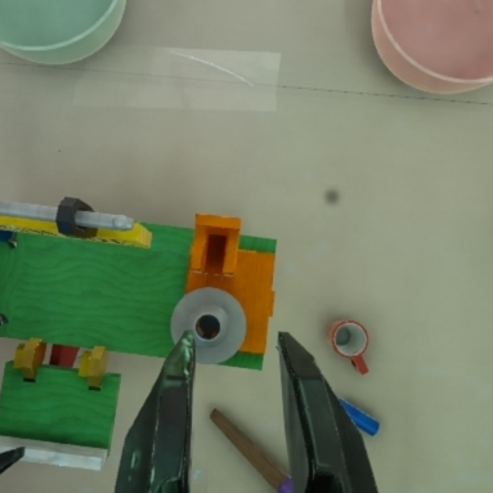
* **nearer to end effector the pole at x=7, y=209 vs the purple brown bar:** The pole
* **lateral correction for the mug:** 0.09 m to the right
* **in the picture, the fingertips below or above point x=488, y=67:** Below
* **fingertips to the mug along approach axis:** 0.12 m
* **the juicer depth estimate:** 0.19 m
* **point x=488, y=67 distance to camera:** 0.32 m
